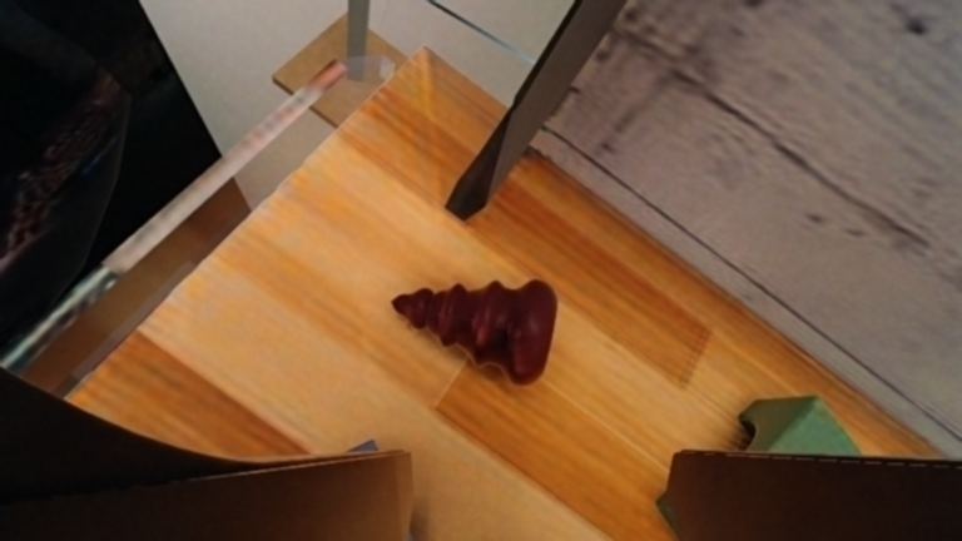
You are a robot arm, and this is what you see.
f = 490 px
Compute the lateral displacement of point (429, 296) from the center of the fingertips. Use centimetres. Answer: 2.8 to the left
Which way must you shift to be aligned with point (336, 392): left or right? Answer: left
Test item: indicate whether point (742, 317) is located left or right of the gripper. Answer: right
Along the approach direction, how far is the dark red tiered tree at (530, 319) past the fingertips, in centimetres? Just the number. Answer: 5.2
Estimate how much forward motion is left before the fingertips come level with point (742, 317). Use centimetres. Just the number. Answer: 10.6
